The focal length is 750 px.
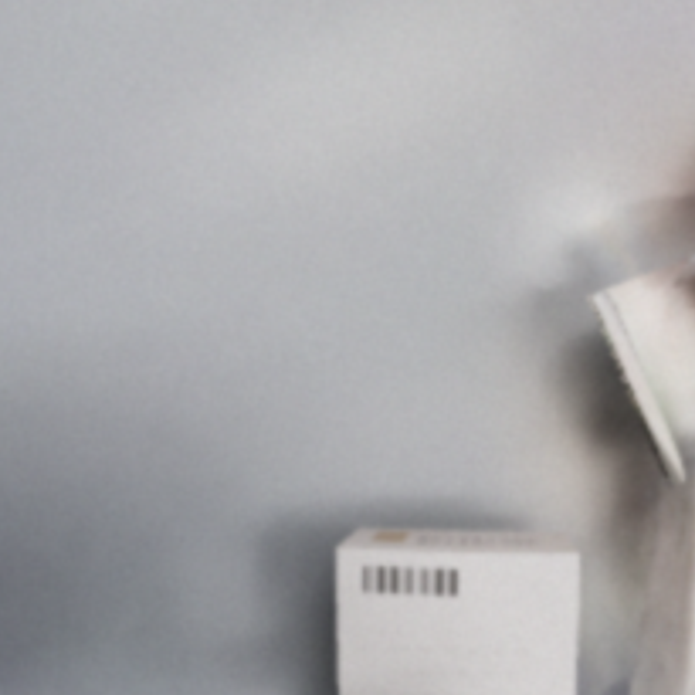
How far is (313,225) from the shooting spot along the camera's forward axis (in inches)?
6.96

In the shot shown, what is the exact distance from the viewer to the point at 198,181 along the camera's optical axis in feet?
0.578

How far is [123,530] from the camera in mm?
168

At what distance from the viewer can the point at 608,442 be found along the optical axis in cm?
17.6

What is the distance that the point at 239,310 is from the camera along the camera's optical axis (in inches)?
6.85

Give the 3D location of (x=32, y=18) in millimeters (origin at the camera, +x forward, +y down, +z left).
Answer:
(178, -86, 88)

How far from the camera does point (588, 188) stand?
0.182 metres

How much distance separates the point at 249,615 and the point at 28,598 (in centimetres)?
5.5

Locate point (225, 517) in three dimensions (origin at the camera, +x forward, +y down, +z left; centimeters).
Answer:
(17.0, 3.9, 2.9)

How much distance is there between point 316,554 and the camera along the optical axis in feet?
0.558

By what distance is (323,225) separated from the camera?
0.581 ft

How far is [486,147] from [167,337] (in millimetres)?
91

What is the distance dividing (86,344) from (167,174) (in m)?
0.045

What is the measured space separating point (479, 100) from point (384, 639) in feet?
0.429

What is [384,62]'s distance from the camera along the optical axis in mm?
182

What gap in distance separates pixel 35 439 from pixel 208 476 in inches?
1.70

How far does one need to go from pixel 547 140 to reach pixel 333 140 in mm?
55

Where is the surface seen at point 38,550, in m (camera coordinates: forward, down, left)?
(0.166, 0.048, 0.075)
